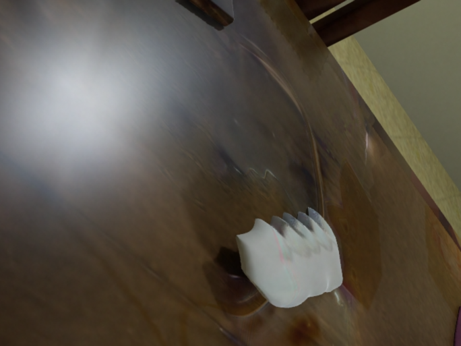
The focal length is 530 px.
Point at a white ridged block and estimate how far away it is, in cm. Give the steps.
Position in the image: (267, 259)
Edges: (281, 219), (299, 304)
Span in pixels = sqrt((299 - 281)^2 + (304 - 219)^2) = 87 px
True span ≈ 9.9 cm
Distance = focal length * true span / span in pixels = 530 * 9.9 / 87 = 60.3 cm
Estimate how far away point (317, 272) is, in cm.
63.5
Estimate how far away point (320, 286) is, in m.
0.639
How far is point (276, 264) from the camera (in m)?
0.585
